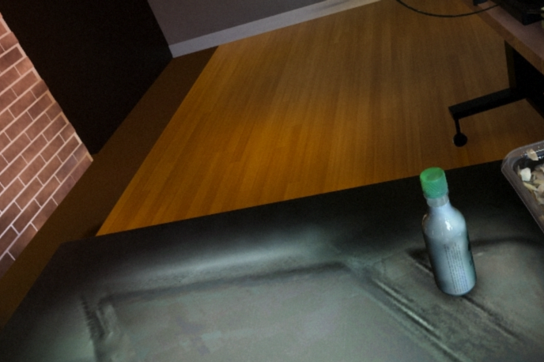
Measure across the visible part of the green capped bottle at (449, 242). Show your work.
Actual span ≈ 4.7 cm
Edges: (426, 249), (468, 238)
Span in pixels = √((468 − 426)² + (249 − 238)²) = 43 px
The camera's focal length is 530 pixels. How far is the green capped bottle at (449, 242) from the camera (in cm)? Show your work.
Distance = focal length × actual span ÷ span in pixels = 530 × 4.7 ÷ 43 = 57.9 cm
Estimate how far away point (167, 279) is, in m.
0.816
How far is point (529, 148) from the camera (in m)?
0.676
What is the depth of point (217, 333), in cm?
69.2
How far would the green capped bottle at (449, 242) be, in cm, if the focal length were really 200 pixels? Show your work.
Distance = focal length × actual span ÷ span in pixels = 200 × 4.7 ÷ 43 = 21.9 cm
